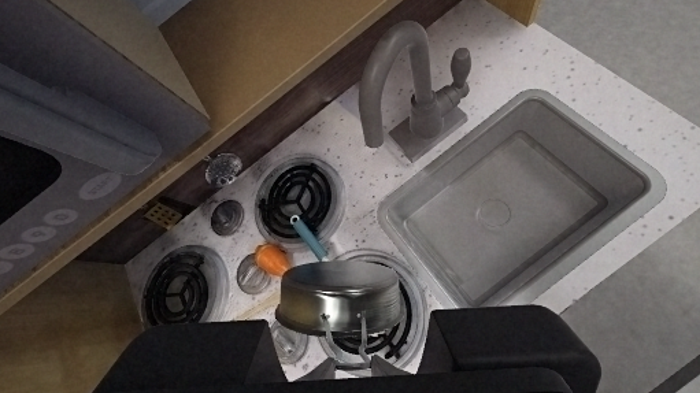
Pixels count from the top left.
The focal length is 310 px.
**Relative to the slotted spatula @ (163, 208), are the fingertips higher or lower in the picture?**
lower

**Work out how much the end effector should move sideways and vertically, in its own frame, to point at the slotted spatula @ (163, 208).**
24.1 cm left, 4.9 cm down

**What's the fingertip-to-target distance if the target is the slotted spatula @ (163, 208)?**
37.4 cm

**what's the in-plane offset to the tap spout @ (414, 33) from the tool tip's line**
5.4 cm right, 15.3 cm up

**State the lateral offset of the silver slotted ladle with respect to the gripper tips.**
17.6 cm left

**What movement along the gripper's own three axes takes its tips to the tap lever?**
12.2 cm right, 13.7 cm up, 23.8 cm forward

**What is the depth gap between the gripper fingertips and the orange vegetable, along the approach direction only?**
22.1 cm

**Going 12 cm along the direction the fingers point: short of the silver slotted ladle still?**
yep

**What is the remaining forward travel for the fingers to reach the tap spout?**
15.8 cm

